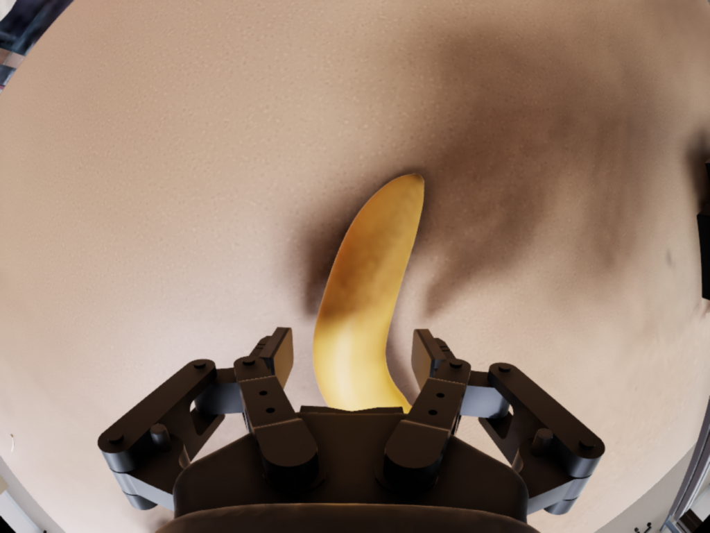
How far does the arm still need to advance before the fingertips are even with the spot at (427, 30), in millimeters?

28

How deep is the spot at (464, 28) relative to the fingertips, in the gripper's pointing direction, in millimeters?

28

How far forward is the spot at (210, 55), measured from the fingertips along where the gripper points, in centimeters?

2.7

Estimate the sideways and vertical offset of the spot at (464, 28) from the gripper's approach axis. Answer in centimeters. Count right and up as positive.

[7.1, 18.9]

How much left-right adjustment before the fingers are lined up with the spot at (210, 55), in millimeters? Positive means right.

-90

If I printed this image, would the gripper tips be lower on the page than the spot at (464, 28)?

yes

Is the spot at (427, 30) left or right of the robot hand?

right

